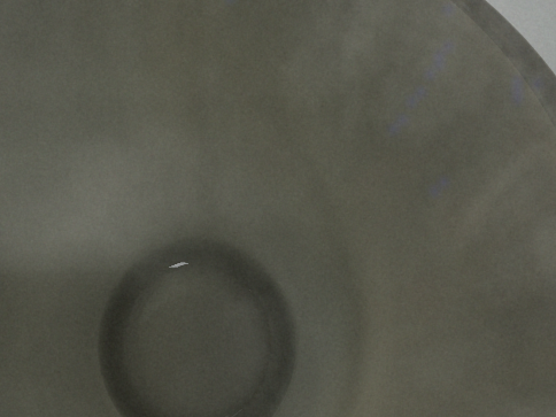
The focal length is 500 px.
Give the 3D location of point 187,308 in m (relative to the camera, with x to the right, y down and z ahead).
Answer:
(-0.023, 0.024, 0.128)

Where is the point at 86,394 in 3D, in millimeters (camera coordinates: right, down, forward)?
(-39, 36, 103)

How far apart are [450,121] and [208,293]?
8.8 cm

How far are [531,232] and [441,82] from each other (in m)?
0.018

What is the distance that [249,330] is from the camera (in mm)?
128

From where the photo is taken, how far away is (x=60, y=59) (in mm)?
66

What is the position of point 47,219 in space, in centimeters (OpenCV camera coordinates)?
(-4.2, 0.2, 8.8)

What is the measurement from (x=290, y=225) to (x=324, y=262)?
0.011m

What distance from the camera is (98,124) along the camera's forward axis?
8.2cm

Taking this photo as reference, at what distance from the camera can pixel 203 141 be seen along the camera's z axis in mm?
95

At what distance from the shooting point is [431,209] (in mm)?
66

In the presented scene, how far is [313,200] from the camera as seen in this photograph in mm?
95

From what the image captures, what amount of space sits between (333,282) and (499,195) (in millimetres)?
52

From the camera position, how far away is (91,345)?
112mm

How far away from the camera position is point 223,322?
5.04 inches

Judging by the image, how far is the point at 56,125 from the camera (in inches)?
2.99

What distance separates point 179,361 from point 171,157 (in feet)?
0.170

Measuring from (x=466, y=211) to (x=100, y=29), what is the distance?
53 mm
